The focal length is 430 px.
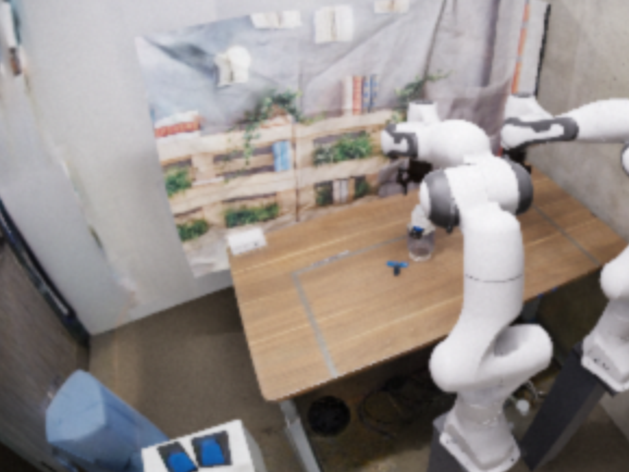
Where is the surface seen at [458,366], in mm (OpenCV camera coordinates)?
(256, 238, 719)

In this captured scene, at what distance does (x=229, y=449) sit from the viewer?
1.60 meters

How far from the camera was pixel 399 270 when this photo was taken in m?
1.45

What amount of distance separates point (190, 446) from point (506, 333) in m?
1.46

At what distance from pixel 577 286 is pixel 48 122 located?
2732mm

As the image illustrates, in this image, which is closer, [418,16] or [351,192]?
[418,16]

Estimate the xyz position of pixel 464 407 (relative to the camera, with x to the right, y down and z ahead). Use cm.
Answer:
(32.1, 38.0, 84.3)

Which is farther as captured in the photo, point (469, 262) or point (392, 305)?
point (392, 305)

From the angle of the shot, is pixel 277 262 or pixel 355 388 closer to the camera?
pixel 277 262

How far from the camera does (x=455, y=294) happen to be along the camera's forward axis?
4.392 feet

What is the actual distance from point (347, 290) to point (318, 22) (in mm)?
890

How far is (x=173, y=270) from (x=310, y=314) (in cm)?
148.6

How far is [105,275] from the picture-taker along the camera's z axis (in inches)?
95.39

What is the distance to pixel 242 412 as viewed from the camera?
6.757ft

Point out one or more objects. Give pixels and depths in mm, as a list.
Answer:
- blue tapered block [96,410]: 1727 mm

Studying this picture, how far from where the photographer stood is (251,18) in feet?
3.97

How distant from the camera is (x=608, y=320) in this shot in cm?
94.2

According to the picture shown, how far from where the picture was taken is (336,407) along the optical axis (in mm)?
1909
